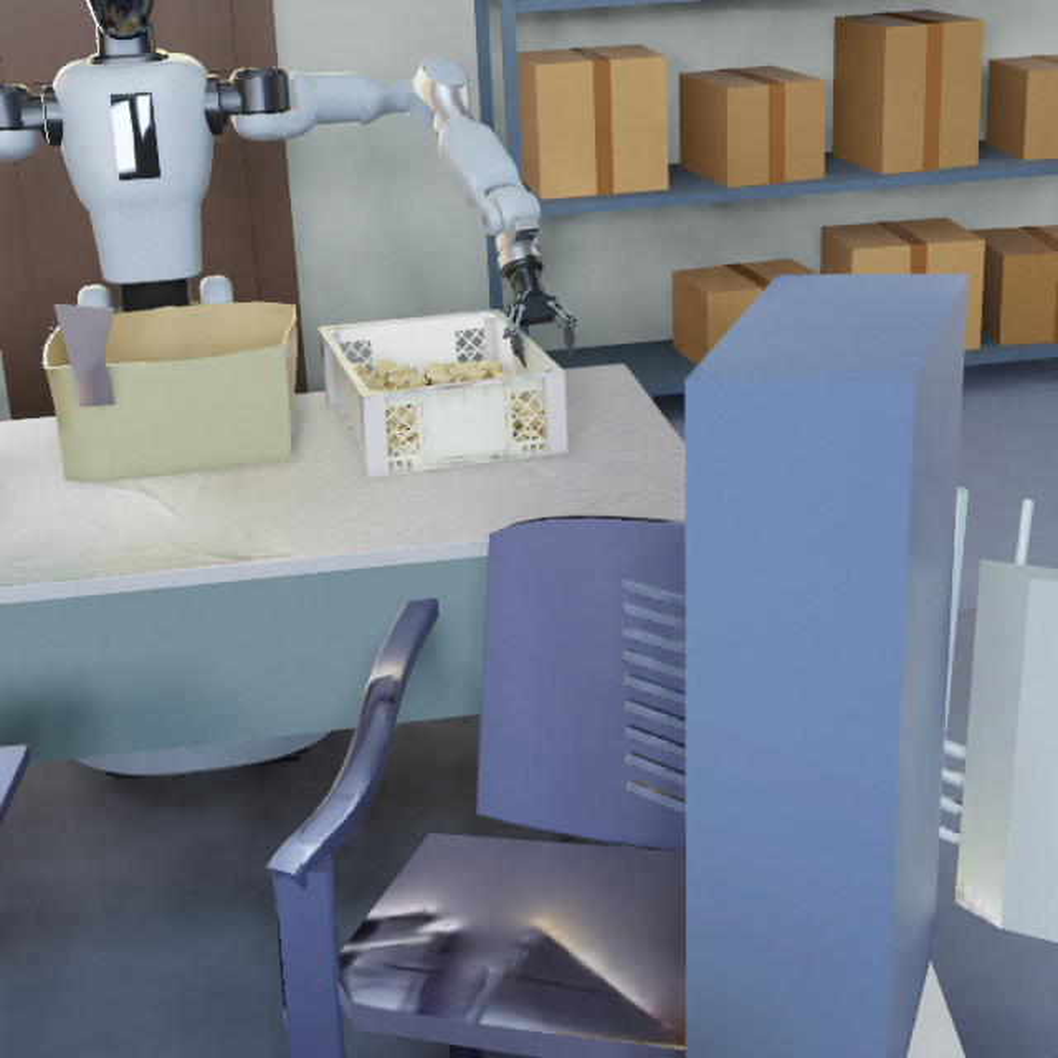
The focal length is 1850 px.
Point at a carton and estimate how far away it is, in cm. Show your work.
Pixel: (100, 359)
Endpoints: (51, 393), (294, 391)
Apparent size = √((294 - 51)² + (393 - 391)²) = 243 px
Actual size ≈ 37.9 cm
Distance = focal length · actual size / apparent size = 1850 · 37.9 / 243 = 288.5 cm
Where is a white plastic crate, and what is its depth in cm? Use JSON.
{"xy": [453, 425], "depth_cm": 294.1}
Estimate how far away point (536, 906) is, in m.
2.337
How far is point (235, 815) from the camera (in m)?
3.471
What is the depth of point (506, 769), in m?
2.529
